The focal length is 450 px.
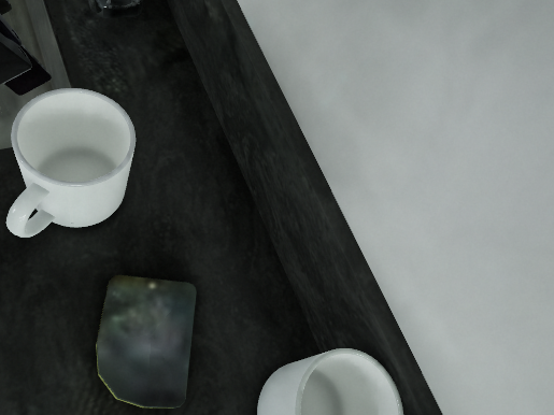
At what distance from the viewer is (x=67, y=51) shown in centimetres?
42.7

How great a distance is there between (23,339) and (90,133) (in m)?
0.162

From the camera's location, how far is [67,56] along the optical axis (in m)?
0.425

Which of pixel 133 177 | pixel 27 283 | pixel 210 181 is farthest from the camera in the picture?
pixel 210 181

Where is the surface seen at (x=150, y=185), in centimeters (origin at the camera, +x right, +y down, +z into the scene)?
(-11.6, -2.1, 40.5)

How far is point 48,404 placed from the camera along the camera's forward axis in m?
0.318

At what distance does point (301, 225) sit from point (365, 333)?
96 millimetres

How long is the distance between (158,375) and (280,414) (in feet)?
0.300

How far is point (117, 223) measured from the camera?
38.2 cm

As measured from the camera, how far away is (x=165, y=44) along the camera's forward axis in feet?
1.547

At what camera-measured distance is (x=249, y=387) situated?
1.213ft

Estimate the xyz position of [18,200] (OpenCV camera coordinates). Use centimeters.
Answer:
(-16.8, -0.5, 29.0)

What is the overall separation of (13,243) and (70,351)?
94 millimetres

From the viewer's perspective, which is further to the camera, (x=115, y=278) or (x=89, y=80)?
(x=89, y=80)

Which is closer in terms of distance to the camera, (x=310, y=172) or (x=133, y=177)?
(x=310, y=172)

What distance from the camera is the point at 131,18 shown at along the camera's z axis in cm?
46.9

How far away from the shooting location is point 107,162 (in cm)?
38.9
